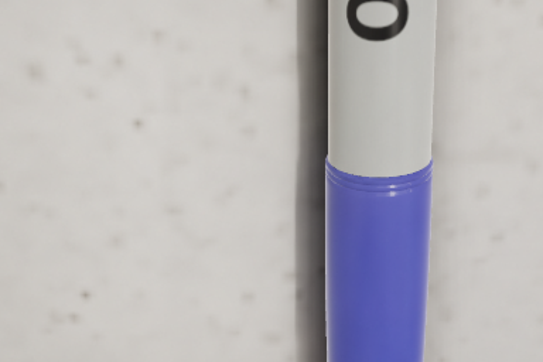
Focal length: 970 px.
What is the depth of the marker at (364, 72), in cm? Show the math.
True size ≈ 1.1 cm
Endpoints: (328, 72), (433, 72)
Size in pixels = 433 - 328 = 105 px
Distance = focal length × true size / size in pixels = 970 × 1.1 / 105 = 10.2 cm
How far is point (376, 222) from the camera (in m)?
0.111
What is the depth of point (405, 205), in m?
0.110
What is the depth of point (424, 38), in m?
0.103
